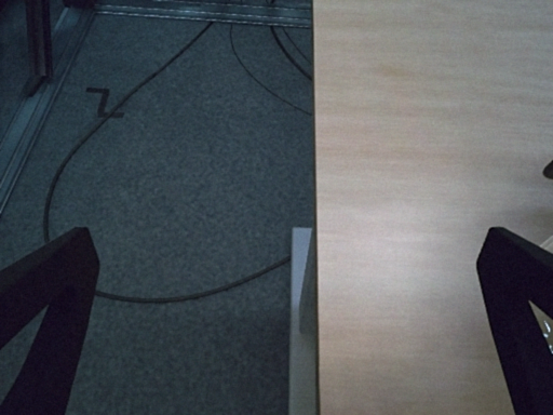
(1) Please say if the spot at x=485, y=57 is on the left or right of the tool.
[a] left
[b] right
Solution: b
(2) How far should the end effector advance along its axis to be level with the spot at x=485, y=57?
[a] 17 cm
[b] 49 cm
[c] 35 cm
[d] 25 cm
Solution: a
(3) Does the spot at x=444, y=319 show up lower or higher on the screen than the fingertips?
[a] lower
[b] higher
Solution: a
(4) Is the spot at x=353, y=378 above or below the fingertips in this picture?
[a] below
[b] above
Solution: a
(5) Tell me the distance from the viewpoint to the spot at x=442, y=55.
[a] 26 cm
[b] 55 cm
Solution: a
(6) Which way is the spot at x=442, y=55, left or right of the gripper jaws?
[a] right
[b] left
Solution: a
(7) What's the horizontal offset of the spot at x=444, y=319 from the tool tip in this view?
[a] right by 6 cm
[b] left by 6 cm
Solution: a
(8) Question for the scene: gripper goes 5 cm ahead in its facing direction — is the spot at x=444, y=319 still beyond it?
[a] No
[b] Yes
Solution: a
